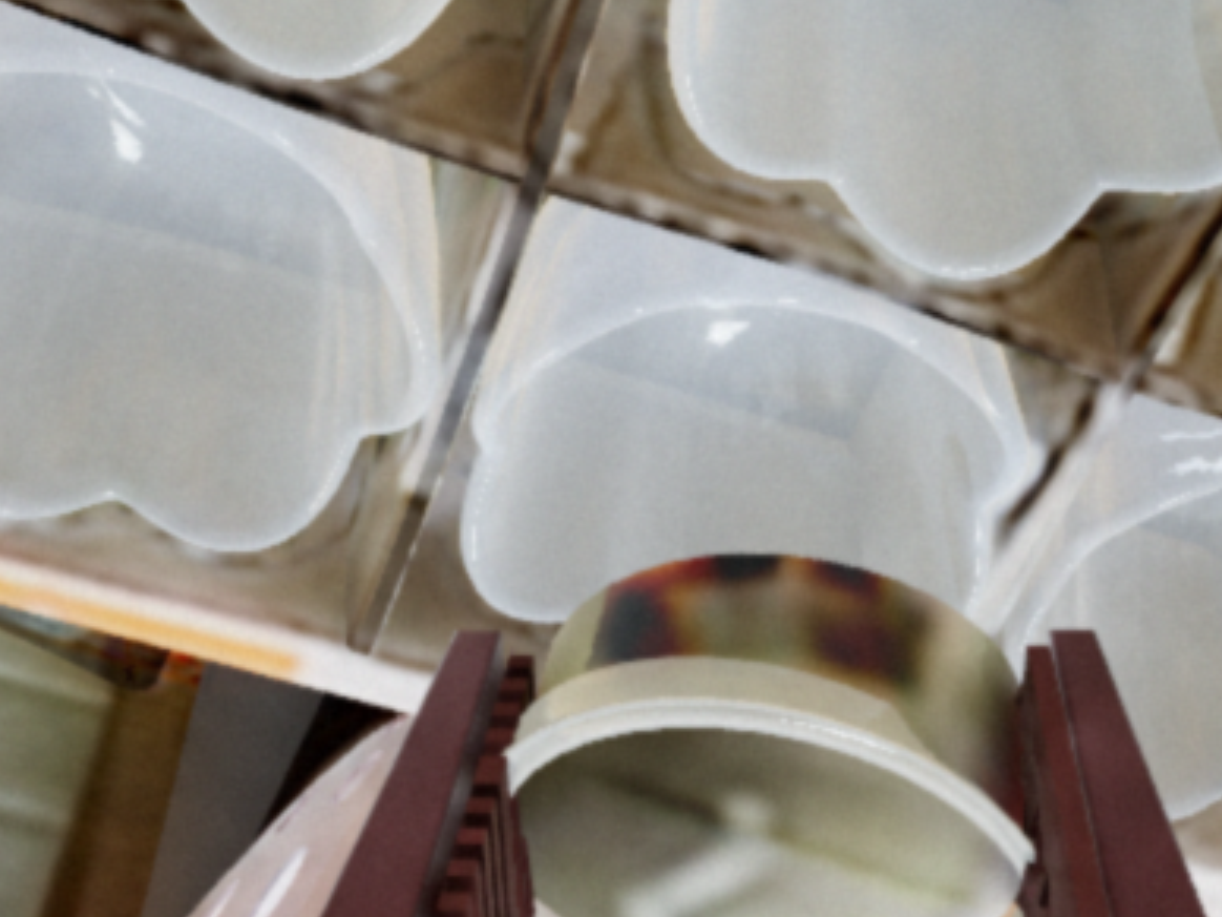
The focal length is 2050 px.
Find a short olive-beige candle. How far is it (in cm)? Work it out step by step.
Location: (817, 694)
Edge pixels: (520, 805), (1023, 805)
Apparent size = 1023 − 520 = 503 px
Physical size ≈ 4.0 cm
Depth = focal length × physical size / apparent size = 2050 × 4.0 / 503 = 16.3 cm
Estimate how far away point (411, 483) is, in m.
0.190
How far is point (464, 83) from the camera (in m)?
0.172
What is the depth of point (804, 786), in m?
0.162
